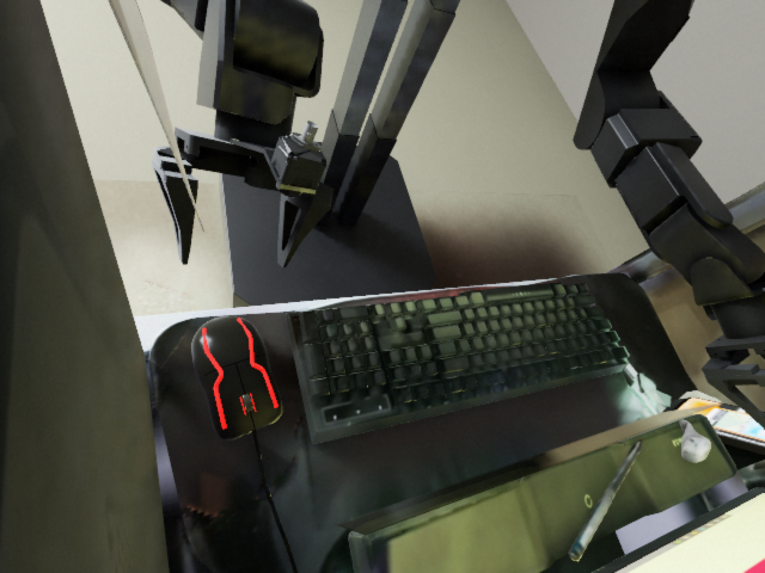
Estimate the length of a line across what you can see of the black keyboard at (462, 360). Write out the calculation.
Physical size ≈ 13.6 cm
Edges: (449, 296), (472, 406)
Size in the image = sqrt((472 - 449)^2 + (406 - 296)^2) = 112 px
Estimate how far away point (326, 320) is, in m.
0.41
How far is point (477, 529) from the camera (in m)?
0.32
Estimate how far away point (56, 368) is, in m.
0.10
